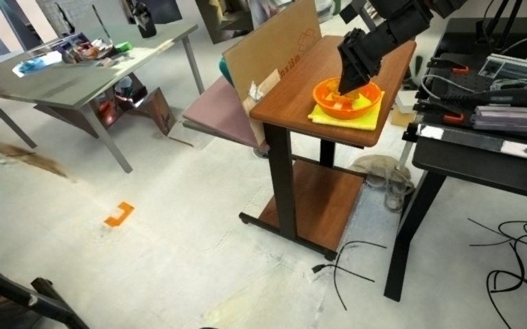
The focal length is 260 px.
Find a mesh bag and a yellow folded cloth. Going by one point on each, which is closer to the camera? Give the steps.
Mesh bag: at (370, 164), depth ≈ 149.3 cm
Yellow folded cloth: at (369, 123), depth ≈ 59.6 cm
Compare the depths: 59.6 < 149.3
Answer: yellow folded cloth
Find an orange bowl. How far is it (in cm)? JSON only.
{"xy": [346, 111], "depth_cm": 58.0}
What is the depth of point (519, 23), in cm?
139.3
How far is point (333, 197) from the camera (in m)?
1.33
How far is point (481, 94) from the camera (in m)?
0.62
